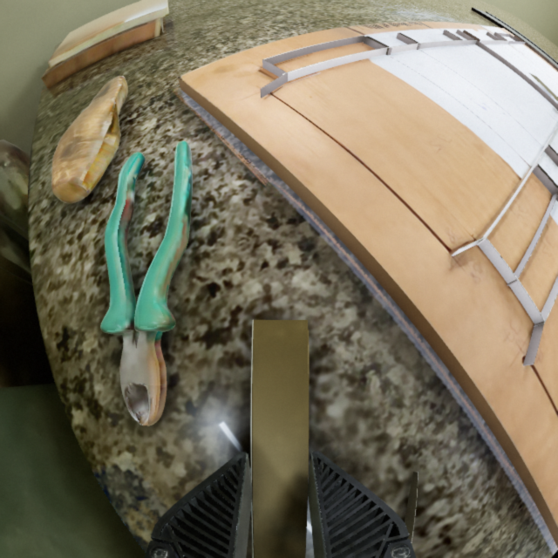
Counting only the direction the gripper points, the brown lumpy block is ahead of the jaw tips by 4.1 inches.
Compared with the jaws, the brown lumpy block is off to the left.
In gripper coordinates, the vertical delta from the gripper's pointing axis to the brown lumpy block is 6.5 inches up.
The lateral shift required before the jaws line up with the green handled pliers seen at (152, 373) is 2.4 inches to the left.
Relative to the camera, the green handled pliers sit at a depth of 4.6 inches.
